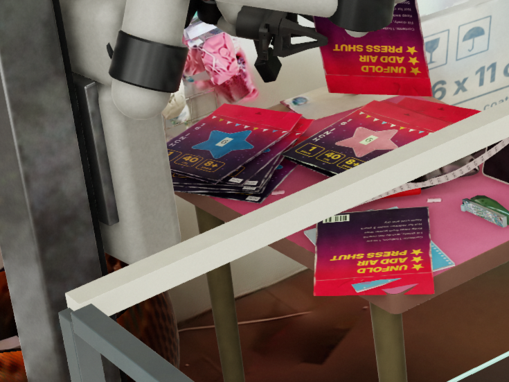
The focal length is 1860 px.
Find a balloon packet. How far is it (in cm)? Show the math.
Location: (406, 249)
Edges: (315, 252), (431, 250)
Apparent size = sqrt((431 - 315)^2 + (252 - 250)^2) = 116 px
Real size: about 17.4 cm
Depth = focal length * real size / apparent size = 1860 * 17.4 / 116 = 279.0 cm
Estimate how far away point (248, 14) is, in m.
2.927
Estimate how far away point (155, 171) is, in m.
2.598
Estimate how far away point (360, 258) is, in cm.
274.2
